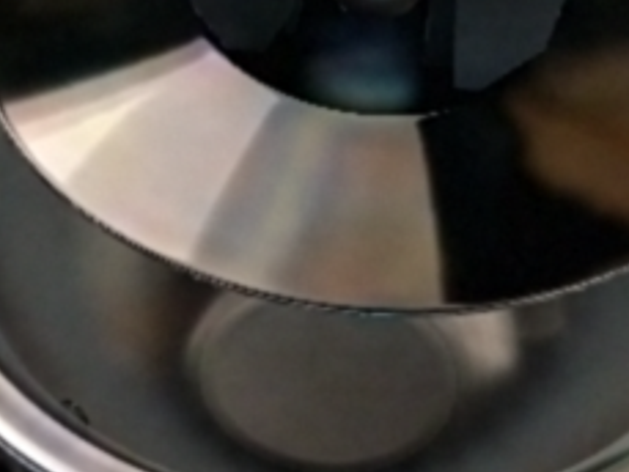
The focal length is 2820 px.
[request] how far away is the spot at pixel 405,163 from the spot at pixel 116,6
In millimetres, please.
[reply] 36
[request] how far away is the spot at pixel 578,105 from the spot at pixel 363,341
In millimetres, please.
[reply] 62
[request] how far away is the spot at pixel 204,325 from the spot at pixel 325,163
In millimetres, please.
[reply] 65
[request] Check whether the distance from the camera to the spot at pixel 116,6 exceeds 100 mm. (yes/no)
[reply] Yes.
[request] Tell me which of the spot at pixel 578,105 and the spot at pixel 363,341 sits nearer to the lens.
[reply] spot at pixel 578,105
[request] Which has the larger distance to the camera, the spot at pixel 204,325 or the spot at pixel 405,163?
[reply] spot at pixel 204,325
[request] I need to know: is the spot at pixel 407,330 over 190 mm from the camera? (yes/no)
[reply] Yes.
